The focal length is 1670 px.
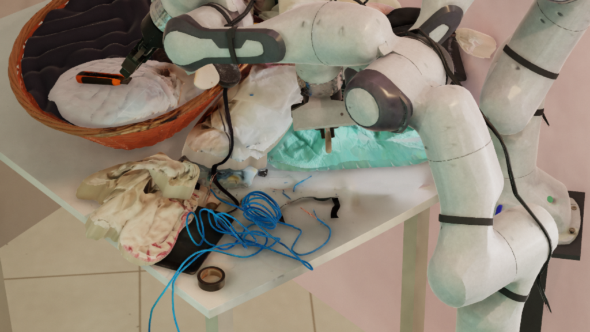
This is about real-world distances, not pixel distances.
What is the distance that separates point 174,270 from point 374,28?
785 mm

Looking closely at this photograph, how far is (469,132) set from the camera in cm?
269.6

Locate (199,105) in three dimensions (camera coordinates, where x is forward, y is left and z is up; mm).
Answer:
(3396, 194, 123)

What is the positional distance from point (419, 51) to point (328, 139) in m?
0.562

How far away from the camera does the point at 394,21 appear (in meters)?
3.492

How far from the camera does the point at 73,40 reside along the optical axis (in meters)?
3.587

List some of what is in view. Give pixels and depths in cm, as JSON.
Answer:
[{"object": "black tape roll", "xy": [220, 283], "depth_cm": 324.5}, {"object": "beige cloth", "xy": [147, 207], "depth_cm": 337.1}]

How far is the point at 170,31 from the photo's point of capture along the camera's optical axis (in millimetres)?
2913

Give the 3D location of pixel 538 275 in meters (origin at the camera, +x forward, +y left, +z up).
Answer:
(2.872, -0.418, -0.187)

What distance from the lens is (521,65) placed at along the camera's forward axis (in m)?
3.076

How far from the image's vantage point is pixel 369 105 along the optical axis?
269.5 cm

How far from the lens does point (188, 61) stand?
2.916 metres

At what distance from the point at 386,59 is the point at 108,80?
79.1 cm

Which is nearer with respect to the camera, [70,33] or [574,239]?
[574,239]

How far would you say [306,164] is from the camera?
11.536 feet

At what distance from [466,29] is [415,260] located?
0.612 metres

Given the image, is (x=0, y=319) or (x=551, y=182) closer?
(x=551, y=182)

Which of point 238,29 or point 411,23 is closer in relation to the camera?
point 238,29
